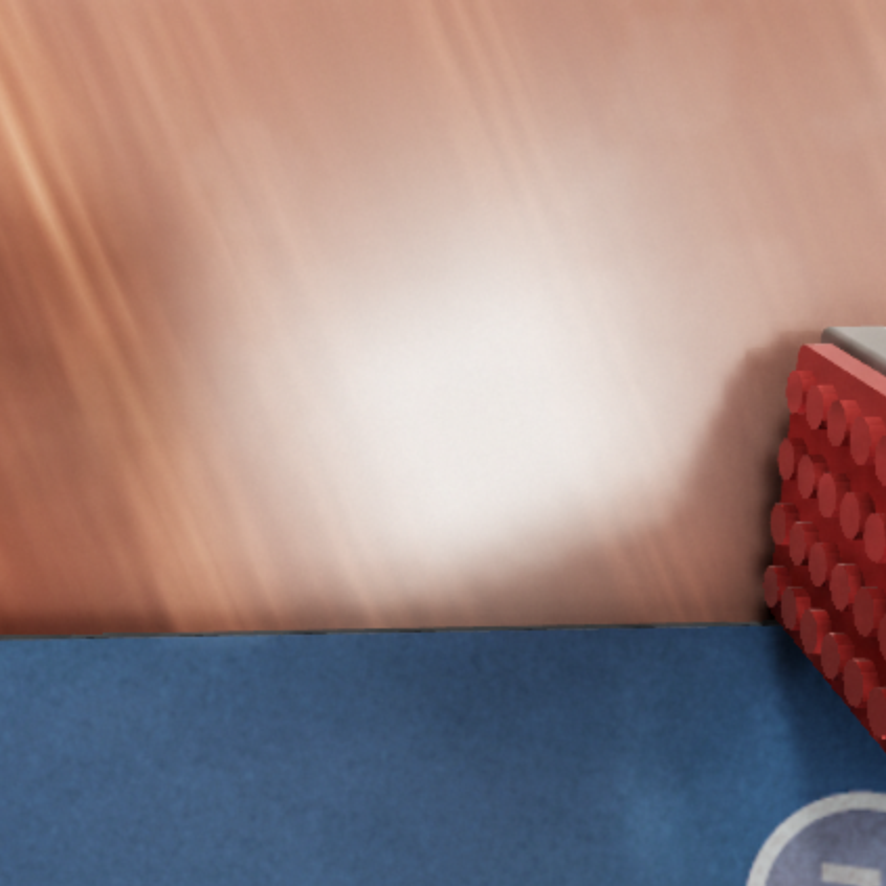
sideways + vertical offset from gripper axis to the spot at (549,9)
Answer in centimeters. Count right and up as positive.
[2.2, 3.4]
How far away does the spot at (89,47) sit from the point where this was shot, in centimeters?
10.5
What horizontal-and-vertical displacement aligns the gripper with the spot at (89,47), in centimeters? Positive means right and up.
[-1.4, 3.1]
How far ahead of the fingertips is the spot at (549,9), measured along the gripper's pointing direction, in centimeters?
0.6
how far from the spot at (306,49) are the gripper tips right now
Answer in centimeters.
3.1
